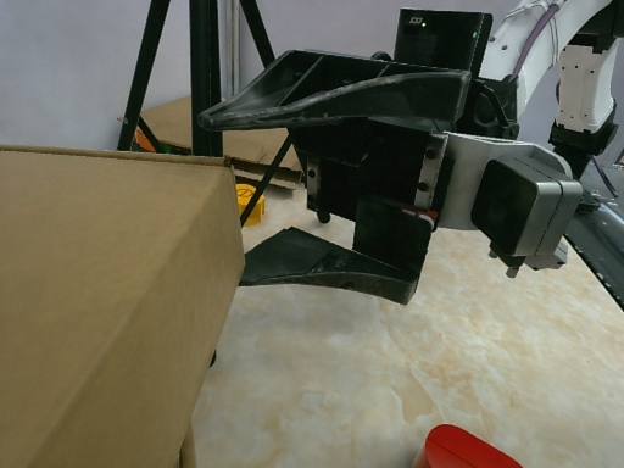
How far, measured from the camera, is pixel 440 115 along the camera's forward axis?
0.168 metres

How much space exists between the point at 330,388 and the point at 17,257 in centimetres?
23.0

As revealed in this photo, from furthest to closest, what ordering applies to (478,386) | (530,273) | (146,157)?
(530,273), (478,386), (146,157)

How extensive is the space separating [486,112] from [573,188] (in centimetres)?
16.5

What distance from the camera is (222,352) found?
0.292 meters

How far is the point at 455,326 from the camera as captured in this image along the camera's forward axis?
0.350 m

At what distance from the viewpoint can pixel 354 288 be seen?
0.774 ft

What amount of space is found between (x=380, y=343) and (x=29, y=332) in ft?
0.924

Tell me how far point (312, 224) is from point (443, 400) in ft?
0.892

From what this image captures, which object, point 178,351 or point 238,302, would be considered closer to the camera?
point 178,351

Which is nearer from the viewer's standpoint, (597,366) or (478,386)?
(478,386)

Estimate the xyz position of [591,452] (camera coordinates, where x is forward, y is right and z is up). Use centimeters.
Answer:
(25.6, 20.2, -15.8)

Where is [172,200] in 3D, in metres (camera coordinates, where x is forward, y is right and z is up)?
(0.138, -0.055, 0.013)

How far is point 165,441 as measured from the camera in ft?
0.351

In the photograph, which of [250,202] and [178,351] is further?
[250,202]

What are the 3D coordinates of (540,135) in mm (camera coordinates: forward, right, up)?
(929, 601, 258)

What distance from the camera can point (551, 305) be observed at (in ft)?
1.297

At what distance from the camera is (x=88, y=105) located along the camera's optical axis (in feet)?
1.750

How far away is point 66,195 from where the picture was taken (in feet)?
0.450

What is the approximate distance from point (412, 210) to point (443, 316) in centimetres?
18.7

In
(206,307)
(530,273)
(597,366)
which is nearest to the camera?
(206,307)

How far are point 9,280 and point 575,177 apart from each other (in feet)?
2.493

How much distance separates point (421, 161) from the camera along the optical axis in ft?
0.709
